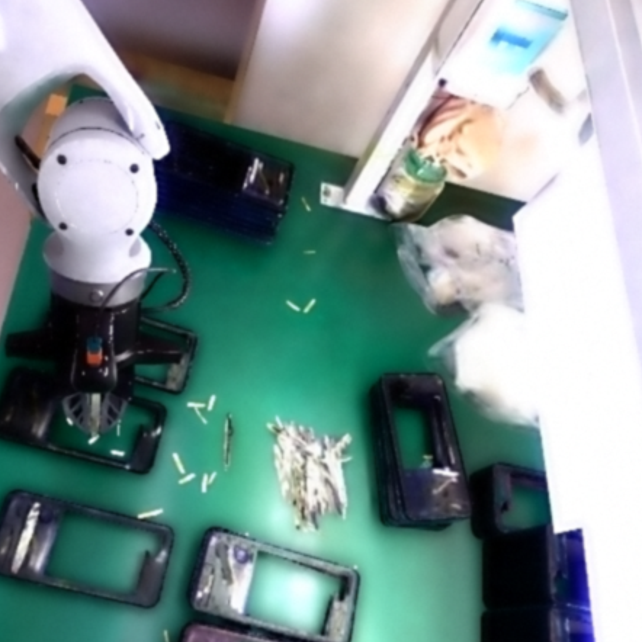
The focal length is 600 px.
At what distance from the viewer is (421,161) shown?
0.813m

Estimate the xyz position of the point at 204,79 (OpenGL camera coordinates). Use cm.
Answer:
(-25.4, 50.6, -133.0)

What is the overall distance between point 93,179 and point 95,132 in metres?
0.028

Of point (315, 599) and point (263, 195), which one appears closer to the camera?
point (315, 599)

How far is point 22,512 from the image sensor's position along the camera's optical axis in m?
0.531

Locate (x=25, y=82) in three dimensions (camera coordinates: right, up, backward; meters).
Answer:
(-0.184, 0.147, -0.374)

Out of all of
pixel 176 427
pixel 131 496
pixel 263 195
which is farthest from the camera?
pixel 263 195

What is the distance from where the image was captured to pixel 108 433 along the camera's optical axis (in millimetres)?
603

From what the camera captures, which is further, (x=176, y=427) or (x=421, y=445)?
(x=421, y=445)

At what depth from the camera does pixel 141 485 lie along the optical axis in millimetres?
589

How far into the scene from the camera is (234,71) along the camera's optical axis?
2023 millimetres

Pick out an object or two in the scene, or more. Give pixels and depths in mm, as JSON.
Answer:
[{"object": "clear bag", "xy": [471, 270], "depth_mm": 843}]

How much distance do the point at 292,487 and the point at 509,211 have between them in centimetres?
56.7

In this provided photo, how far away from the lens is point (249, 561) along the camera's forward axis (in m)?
0.575

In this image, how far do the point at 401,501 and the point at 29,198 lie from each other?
1.481 ft

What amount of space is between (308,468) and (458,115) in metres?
0.437

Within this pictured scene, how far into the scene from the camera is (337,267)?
0.812 m

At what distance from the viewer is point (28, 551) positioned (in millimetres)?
517
